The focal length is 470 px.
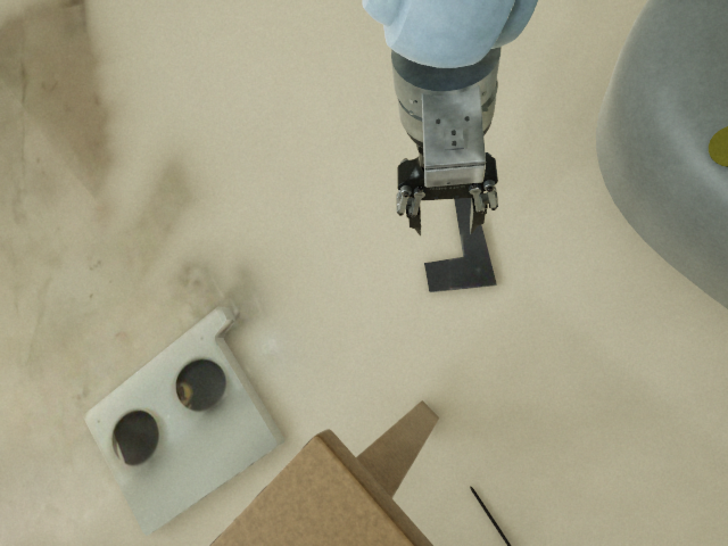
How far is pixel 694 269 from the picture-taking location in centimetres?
54.5

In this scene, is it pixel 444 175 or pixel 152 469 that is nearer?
pixel 444 175

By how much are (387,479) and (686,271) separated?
46.3cm

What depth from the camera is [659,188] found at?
0.490m

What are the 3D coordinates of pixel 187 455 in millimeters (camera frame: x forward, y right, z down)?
(739, -276, 285)

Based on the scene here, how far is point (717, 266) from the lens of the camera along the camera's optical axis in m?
0.499

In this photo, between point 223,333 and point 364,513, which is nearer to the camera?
point 364,513

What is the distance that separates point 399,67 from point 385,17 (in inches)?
2.12

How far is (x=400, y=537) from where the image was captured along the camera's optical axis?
0.790 feet

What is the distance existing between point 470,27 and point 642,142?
32.2cm

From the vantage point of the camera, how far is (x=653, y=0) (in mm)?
495

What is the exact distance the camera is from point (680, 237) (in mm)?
513

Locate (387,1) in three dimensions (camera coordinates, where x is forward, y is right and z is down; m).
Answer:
(0.261, 0.013, -0.150)

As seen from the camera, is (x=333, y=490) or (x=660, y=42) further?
(x=660, y=42)

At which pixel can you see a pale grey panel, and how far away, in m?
(170, 414), 0.757 m

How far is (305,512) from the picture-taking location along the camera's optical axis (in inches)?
10.00

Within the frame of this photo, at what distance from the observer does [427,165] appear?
0.300m

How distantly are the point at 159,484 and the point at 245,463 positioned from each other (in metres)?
0.150
